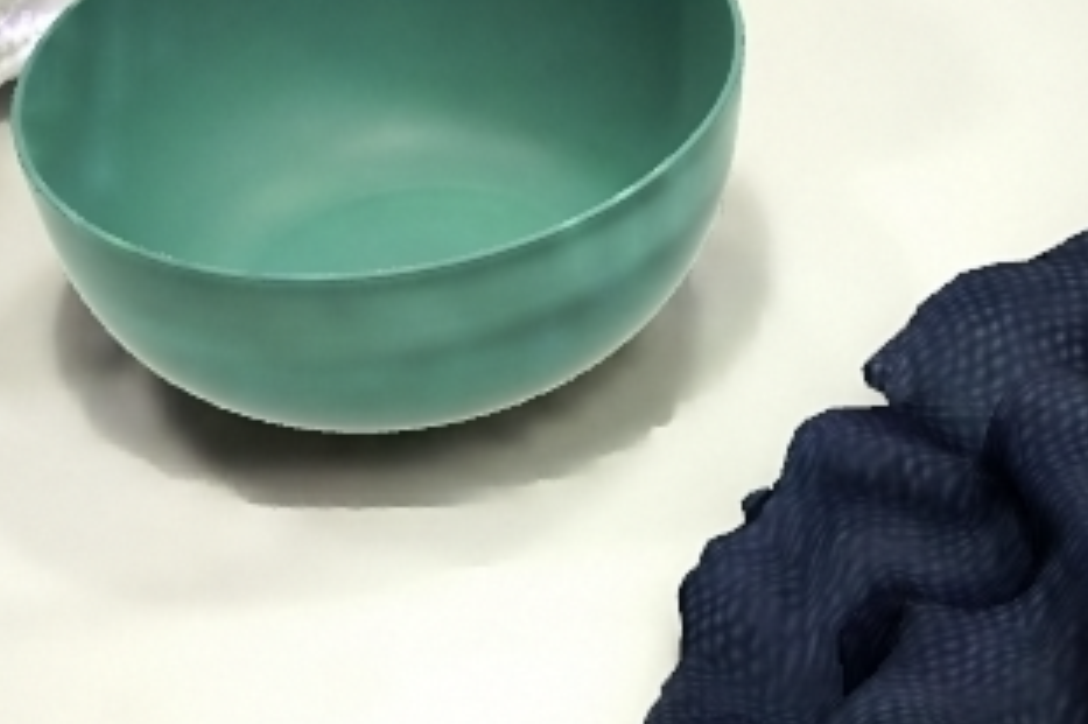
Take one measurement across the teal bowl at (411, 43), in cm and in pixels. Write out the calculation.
Physical size ≈ 17.2 cm
Edges: (42, 224), (741, 84)
Size in the image = √((741 - 42)² + (224 - 84)²) = 713 px
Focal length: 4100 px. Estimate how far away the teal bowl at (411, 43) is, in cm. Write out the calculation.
Depth = focal length · physical size / size in the image = 4100 · 17.2 / 713 = 98.9 cm
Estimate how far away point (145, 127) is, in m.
1.00
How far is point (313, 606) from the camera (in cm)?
89.5
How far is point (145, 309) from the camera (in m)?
0.91
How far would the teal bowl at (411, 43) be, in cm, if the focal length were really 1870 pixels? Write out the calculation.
Depth = focal length · physical size / size in the image = 1870 · 17.2 / 713 = 45.1 cm
